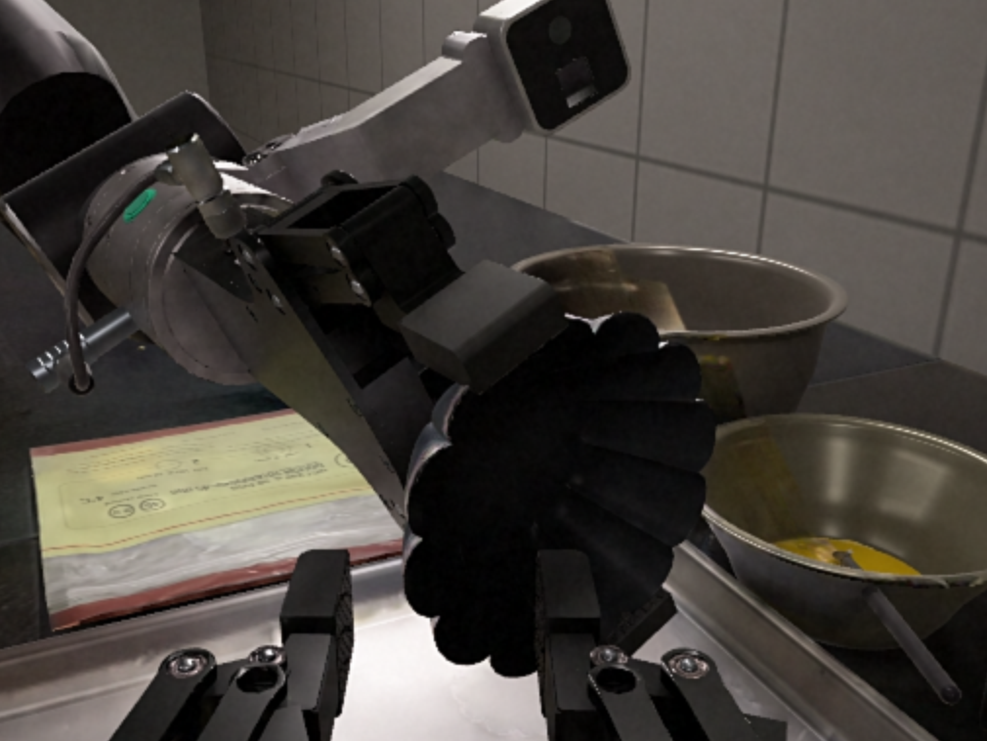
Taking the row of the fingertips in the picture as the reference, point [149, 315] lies above it.
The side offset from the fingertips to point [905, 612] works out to 0.197 meters right.
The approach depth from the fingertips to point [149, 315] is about 0.121 meters.
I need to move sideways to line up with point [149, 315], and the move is 0.083 meters left.
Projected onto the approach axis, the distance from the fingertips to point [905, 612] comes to 0.228 meters.
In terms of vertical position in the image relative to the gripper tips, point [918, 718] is further down.
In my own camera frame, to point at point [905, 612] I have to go down.
